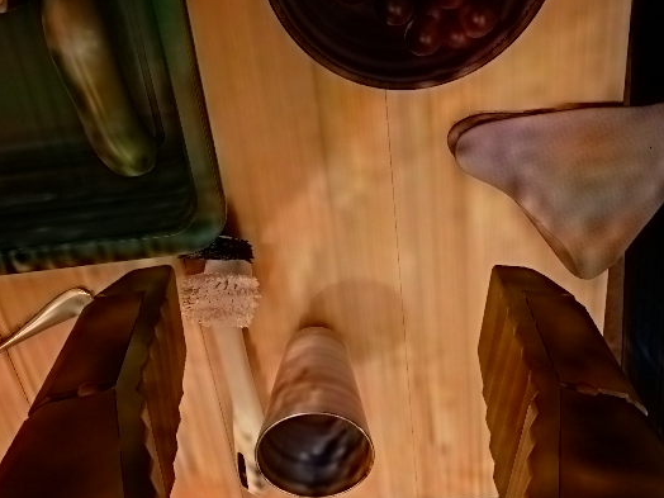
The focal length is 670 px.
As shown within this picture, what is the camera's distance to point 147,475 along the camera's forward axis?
0.282 ft

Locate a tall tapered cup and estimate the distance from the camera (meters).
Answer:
(307, 390), 0.419 meters

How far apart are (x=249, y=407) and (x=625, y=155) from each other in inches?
12.40

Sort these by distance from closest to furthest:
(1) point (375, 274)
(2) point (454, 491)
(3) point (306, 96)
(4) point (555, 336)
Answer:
(4) point (555, 336), (3) point (306, 96), (1) point (375, 274), (2) point (454, 491)

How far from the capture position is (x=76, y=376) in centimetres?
10.4

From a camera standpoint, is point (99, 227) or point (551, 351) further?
point (99, 227)

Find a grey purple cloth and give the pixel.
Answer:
[553,171]

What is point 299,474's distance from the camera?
44.5 cm

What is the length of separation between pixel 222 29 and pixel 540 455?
1.161ft

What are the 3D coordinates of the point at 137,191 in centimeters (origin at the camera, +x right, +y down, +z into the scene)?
(-12.4, -3.6, 42.4)

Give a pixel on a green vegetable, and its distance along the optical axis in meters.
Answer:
[134, 148], 0.391 meters

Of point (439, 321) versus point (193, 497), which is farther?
point (193, 497)

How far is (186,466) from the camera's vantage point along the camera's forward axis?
1.855 feet

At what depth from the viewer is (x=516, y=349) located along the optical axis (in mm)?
117

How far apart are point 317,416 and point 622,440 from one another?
407 millimetres

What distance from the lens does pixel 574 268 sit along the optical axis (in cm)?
47.1

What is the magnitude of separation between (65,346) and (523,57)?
14.06 inches

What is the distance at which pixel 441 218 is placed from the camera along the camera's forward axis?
17.93 inches

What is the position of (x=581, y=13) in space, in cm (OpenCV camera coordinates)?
(14.6, -13.9, 39.1)

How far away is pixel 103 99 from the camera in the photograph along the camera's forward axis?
14.79 inches
